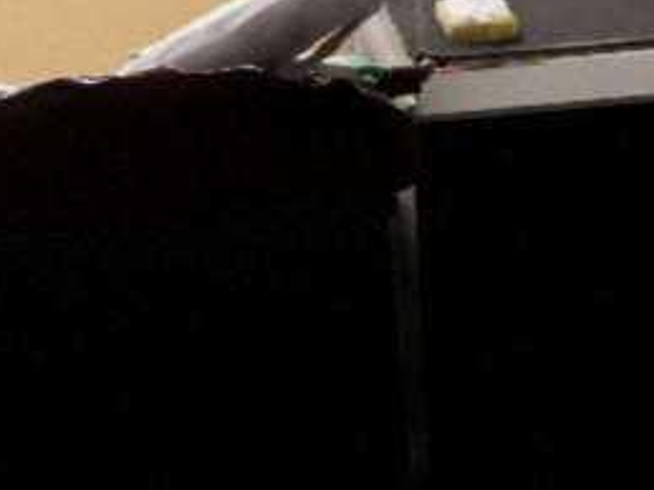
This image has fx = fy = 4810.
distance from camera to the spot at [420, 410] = 15.4 feet
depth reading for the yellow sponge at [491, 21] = 14.8 feet
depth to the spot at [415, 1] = 15.3 feet
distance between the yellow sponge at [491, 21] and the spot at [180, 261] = 1.2 feet
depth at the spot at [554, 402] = 15.3 feet
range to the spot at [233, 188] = 14.5 feet
